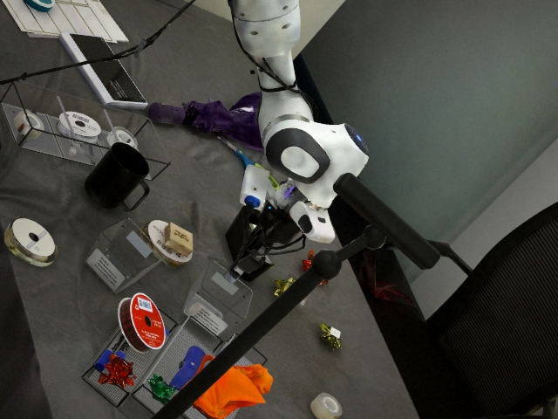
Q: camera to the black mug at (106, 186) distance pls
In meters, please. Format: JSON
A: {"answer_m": 2.9}
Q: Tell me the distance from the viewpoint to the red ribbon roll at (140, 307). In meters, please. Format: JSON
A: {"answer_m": 2.7}
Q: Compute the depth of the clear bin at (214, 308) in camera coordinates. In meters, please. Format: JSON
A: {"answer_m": 2.8}
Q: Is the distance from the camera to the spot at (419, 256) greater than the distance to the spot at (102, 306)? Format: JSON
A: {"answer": false}
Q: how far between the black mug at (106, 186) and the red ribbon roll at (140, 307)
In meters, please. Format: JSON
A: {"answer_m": 0.3}
